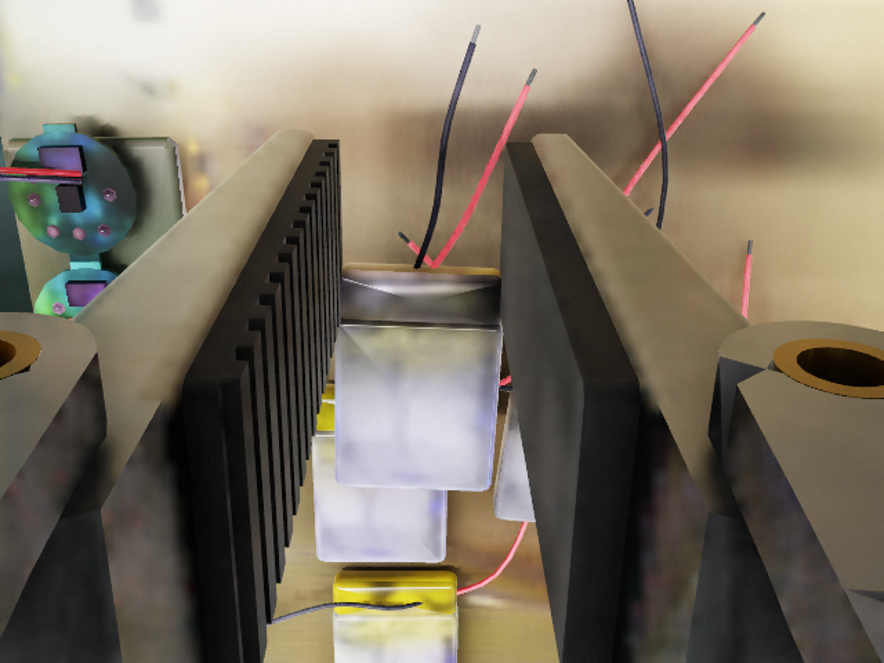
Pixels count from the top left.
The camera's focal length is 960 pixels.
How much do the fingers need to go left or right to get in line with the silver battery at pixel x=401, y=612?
0.4 cm to the left
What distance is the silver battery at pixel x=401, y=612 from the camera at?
15.2 cm
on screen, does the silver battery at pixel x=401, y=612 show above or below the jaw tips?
below
